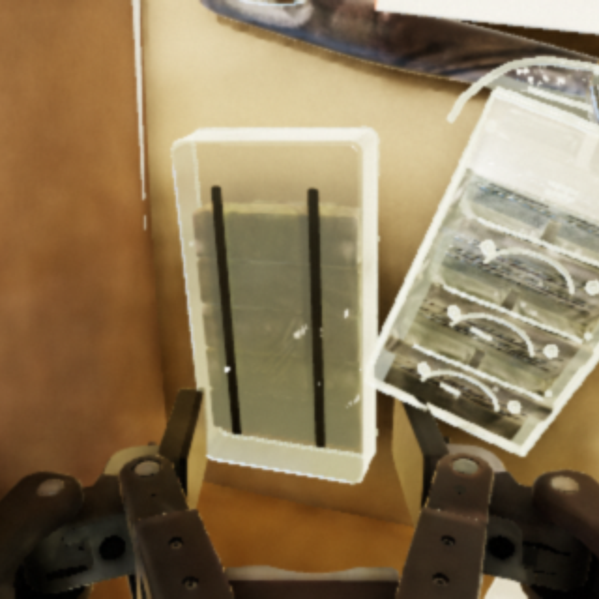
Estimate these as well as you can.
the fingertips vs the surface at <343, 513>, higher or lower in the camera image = higher
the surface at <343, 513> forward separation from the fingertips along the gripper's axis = 8 mm
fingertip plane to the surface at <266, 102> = 6 mm
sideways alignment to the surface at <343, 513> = right: 15 mm
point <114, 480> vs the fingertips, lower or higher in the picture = lower
